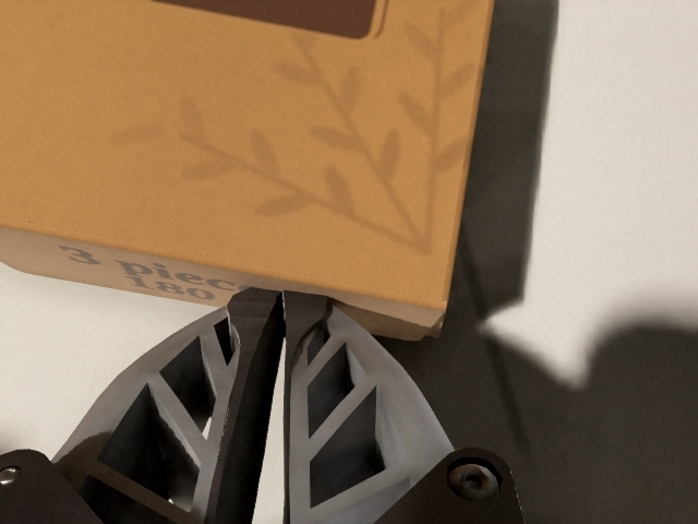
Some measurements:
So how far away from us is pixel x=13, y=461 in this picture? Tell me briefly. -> Pixel x=13, y=461 appears at a camera distance of 7.9 centimetres.
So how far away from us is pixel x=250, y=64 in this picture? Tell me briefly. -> Pixel x=250, y=64 appears at a camera distance of 13.0 centimetres.
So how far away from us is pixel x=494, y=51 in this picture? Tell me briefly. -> Pixel x=494, y=51 appears at a camera distance of 18.8 centimetres.
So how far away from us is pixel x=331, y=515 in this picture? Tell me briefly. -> Pixel x=331, y=515 appears at a camera distance of 8.2 centimetres.
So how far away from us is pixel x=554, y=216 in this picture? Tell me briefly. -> Pixel x=554, y=216 appears at a camera distance of 17.7 centimetres.
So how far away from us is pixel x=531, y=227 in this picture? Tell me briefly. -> Pixel x=531, y=227 appears at a camera distance of 17.6 centimetres.
